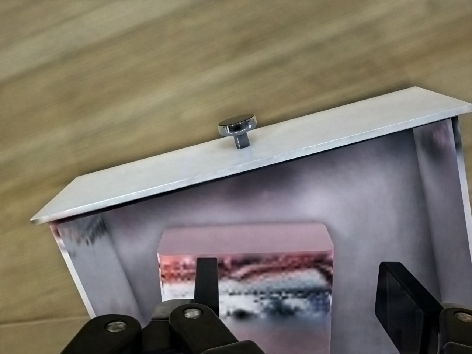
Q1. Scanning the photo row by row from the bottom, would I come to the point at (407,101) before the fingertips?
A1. No.

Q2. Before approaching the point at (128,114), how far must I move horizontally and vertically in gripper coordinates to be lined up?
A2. Go 70 millimeters left and 55 millimeters up.

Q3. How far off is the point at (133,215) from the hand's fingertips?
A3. I'd put it at 89 millimeters.

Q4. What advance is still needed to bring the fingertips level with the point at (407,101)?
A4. That'd be 26 millimeters.

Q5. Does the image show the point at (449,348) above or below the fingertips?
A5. In the image, the point at (449,348) is below the fingertips.

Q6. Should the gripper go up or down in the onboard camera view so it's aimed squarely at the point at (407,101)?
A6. It's up.

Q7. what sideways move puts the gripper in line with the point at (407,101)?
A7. Around 47 millimeters right.

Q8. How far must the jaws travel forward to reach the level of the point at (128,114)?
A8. 59 millimeters from the fingertips.

